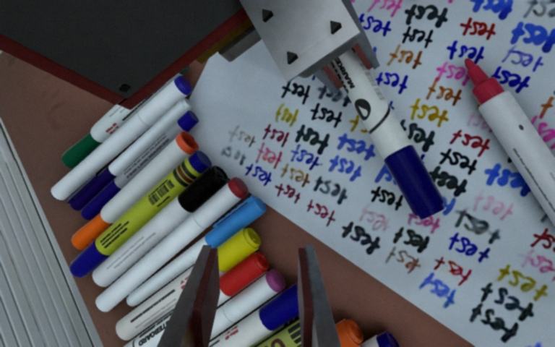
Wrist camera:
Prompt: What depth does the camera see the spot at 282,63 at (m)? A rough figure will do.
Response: Maybe 0.13 m.

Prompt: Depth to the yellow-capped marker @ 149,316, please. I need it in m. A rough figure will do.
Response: Maybe 0.29 m.

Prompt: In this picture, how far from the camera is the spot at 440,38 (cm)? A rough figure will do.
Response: The depth is 23 cm.

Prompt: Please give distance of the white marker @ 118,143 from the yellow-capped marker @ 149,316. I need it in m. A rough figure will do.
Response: My estimate is 0.13 m.

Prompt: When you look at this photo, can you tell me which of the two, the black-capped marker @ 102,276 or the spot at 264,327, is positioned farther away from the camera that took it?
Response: The black-capped marker @ 102,276 sits farther back.

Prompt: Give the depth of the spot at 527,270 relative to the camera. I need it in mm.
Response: Depth: 213 mm.

